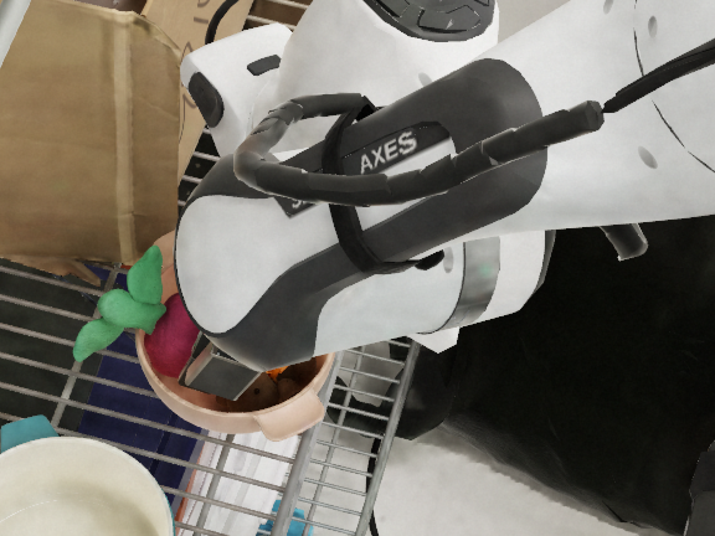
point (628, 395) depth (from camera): 2.0 m.
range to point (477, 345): 2.0 m.
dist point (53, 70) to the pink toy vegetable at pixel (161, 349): 0.2 m.
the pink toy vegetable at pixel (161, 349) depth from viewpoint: 1.3 m.
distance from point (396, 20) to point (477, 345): 1.0 m.
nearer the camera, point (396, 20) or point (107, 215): Point (396, 20).
